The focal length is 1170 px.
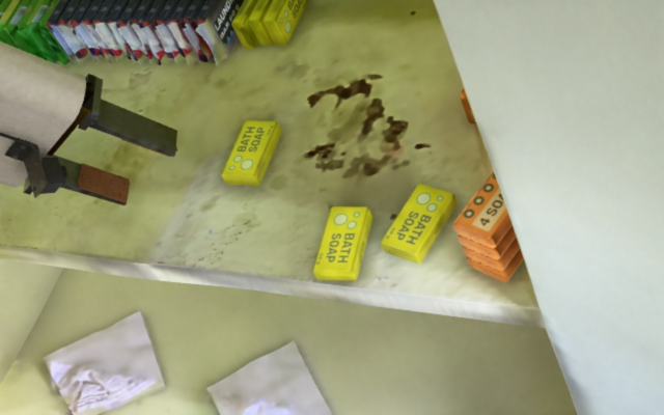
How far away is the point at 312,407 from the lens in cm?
146.6

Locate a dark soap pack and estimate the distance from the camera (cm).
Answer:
[54,15], 127.7 cm

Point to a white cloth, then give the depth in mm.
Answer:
(101, 362), 1610 mm

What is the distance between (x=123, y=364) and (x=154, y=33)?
55.8 centimetres

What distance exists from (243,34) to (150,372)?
56.8 centimetres

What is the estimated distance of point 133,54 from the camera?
4.172 ft

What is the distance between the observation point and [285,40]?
3.951 feet

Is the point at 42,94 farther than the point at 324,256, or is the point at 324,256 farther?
the point at 324,256

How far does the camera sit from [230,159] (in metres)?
1.113

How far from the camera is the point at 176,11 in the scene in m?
1.211

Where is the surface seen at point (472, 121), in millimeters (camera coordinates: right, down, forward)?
(127, -77, 1055)

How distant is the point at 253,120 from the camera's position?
113.6cm

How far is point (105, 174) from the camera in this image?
1.066 meters

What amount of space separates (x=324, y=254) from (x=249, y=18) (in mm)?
312

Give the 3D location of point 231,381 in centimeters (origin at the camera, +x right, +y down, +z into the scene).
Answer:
(-13.1, 22.7, 152.3)

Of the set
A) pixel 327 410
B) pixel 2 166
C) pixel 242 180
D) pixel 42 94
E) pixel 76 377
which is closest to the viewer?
pixel 42 94

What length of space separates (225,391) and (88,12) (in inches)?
20.95

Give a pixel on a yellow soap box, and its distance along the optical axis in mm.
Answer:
(244, 164), 1103 mm

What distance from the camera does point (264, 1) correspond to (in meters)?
1.205

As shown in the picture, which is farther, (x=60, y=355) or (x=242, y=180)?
(x=60, y=355)
